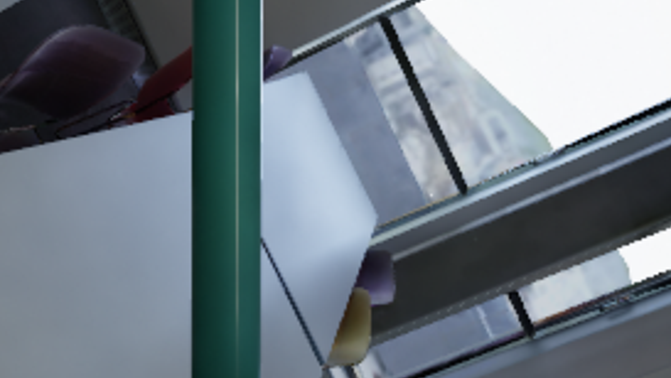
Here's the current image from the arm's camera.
[request] The green hanger located at [224, 214] — depth in cm?
[reply] 9
[request] What's the z-distance of the spot at [57, 332] from the camera in cm?
[reply] 106
[request] How far away from the viewer does the spot at [188, 173] sit in cm?
[reply] 170
[request] Is the spot at [188, 256] more than 350 centimeters from where the picture was taken?
[reply] Nope.
